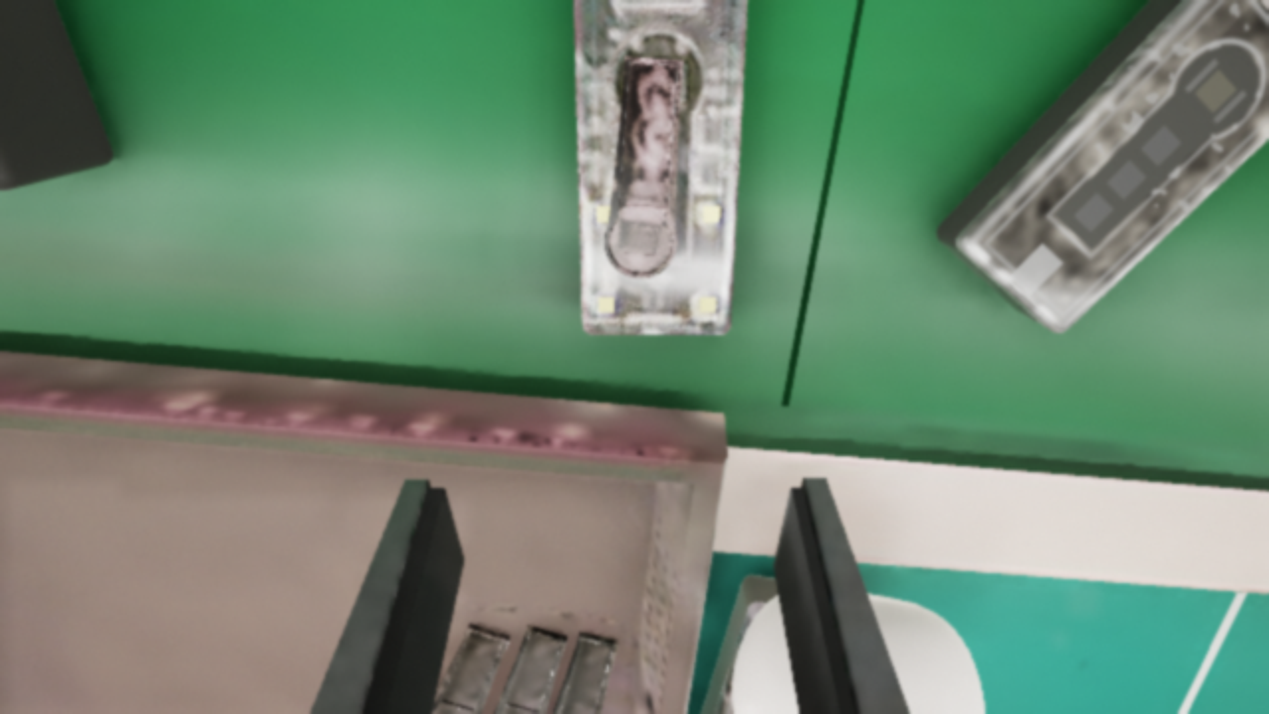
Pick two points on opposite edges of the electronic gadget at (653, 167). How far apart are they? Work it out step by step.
Real span ≈ 4.3 cm
Endpoints: (578, 167), (739, 167)
Span in the image = 739 - 578 = 161 px
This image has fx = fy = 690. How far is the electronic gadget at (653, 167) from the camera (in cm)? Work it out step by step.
Distance from the camera = focal length × real span / span in the image = 690 × 4.3 / 161 = 18.4 cm
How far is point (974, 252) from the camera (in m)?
0.191
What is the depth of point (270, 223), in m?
0.212
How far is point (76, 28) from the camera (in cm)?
19.3
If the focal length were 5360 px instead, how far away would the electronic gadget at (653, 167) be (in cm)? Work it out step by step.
Distance from the camera = focal length × real span / span in the image = 5360 × 4.3 / 161 = 143.2 cm
